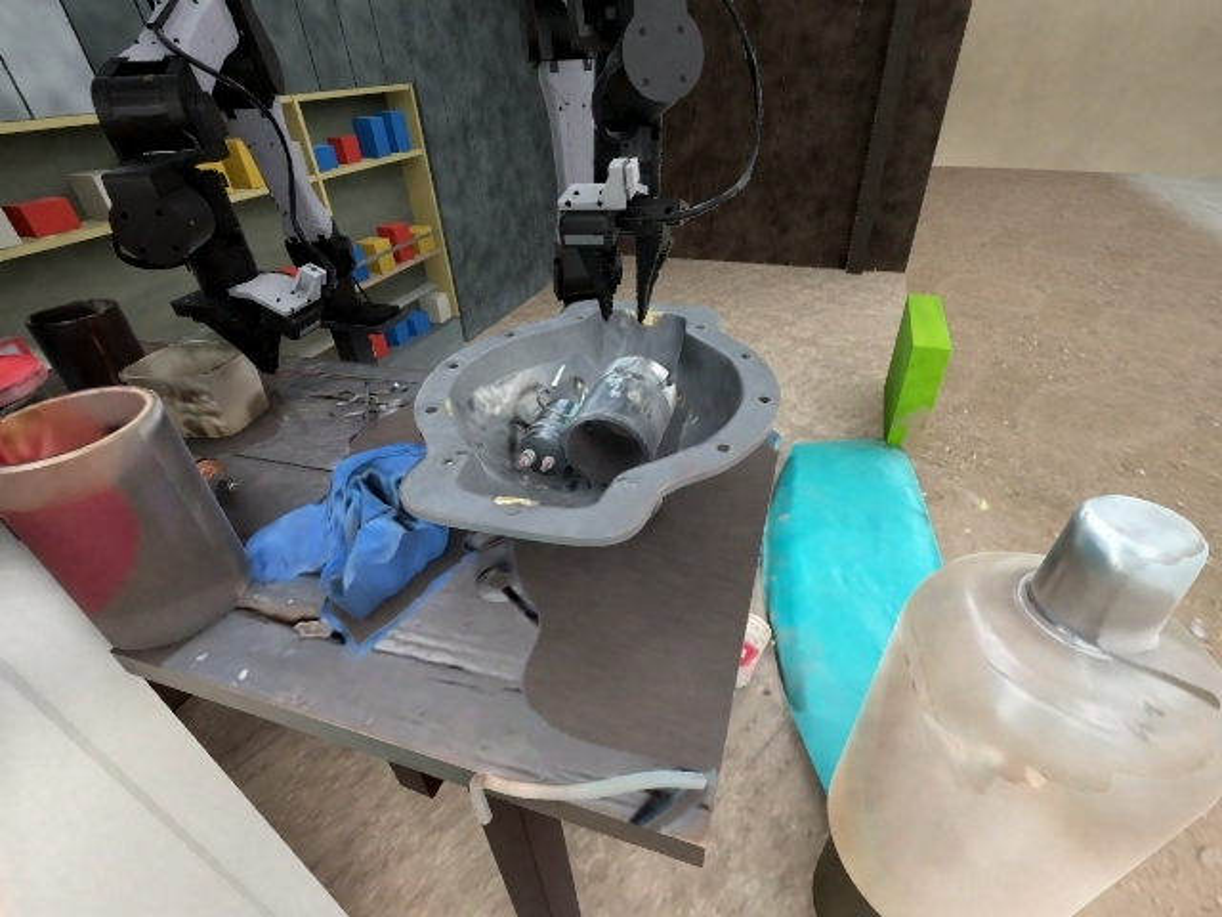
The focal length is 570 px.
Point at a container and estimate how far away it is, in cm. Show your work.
Location: (1142, 577)
Opposite edges: (1077, 639), (1155, 504)
Size in pixels = sqrt((1155 - 1077)^2 + (639 - 504)^2) = 156 px
Physical size ≈ 11.8 cm
Distance = focal length * physical size / size in pixels = 570 * 11.8 / 156 = 43.1 cm
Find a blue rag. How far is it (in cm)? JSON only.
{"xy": [394, 545], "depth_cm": 44.7}
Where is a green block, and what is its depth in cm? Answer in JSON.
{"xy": [921, 388], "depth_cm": 166.3}
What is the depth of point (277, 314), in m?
0.568
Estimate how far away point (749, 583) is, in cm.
46.4
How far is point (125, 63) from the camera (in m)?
0.503
